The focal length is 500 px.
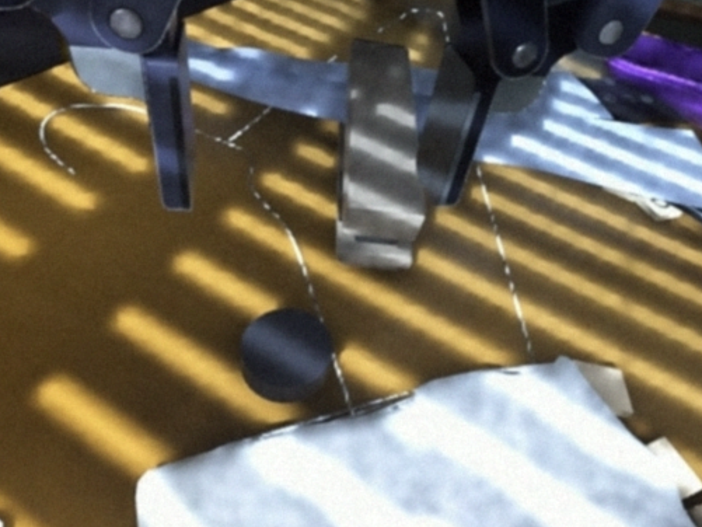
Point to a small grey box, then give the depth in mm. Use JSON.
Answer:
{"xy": [365, 206], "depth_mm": 188}

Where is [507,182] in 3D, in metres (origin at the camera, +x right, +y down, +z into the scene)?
(0.089, -0.047, 0.276)

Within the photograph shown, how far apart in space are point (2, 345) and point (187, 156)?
11.0cm

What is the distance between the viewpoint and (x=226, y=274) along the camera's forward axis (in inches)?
7.95

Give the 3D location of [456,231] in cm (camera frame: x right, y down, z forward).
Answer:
(5.2, -1.7, 24.1)

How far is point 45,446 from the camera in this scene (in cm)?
15.1

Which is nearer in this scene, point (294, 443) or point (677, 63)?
point (294, 443)

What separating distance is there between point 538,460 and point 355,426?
0.060 m

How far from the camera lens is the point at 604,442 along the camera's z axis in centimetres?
16.6

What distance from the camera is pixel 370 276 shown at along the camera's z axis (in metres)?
0.213

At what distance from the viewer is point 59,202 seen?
0.698ft

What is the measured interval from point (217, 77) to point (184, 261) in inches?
4.54

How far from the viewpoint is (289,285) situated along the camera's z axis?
203mm

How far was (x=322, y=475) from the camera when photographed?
14.9cm

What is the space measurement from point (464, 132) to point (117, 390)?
0.133 m

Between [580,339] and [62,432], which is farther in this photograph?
[580,339]

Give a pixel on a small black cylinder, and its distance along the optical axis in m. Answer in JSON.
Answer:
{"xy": [285, 367], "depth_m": 0.166}

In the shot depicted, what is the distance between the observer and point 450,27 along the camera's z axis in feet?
1.376

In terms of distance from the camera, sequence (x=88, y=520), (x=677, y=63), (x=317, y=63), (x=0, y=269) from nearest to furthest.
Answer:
(x=88, y=520) < (x=0, y=269) < (x=317, y=63) < (x=677, y=63)

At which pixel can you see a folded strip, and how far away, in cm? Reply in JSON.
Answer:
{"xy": [650, 171], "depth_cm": 27.3}
